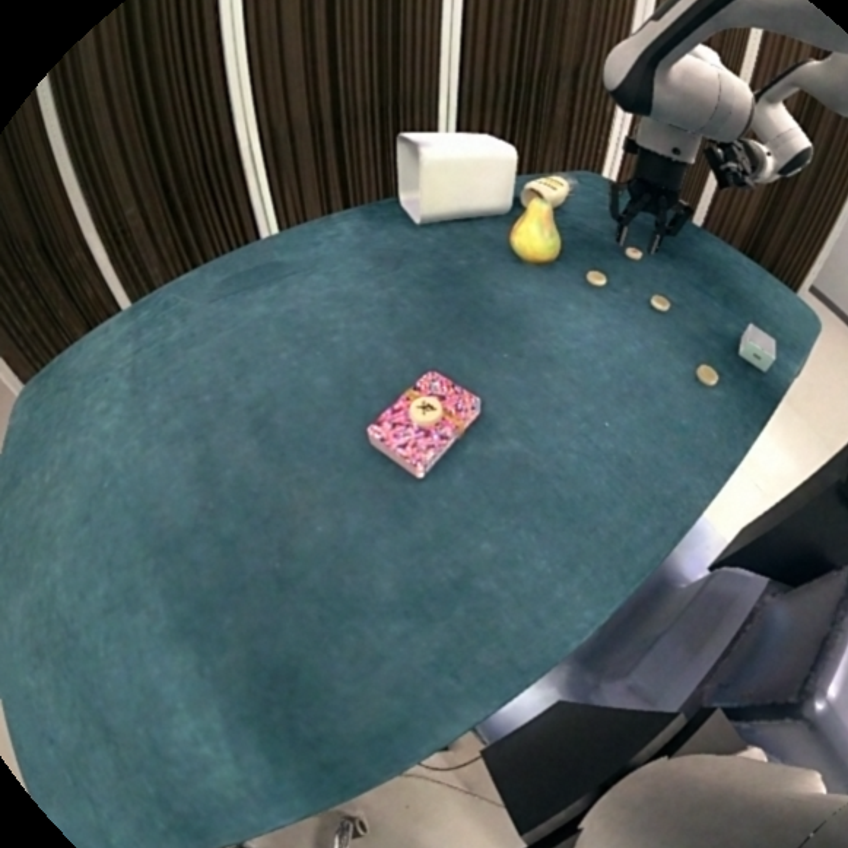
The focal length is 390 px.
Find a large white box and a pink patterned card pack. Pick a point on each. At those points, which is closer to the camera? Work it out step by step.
Large white box: at (478, 171), depth ≈ 48.6 cm
Pink patterned card pack: at (416, 442), depth ≈ 29.3 cm
Compare the depths: 29.3 < 48.6
Closer to the camera: pink patterned card pack
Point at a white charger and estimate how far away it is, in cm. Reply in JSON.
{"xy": [758, 351], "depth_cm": 39.1}
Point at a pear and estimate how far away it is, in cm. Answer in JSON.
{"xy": [526, 241], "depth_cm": 45.4}
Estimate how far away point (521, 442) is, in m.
0.32
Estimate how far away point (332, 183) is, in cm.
78.7
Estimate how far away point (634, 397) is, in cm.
35.5
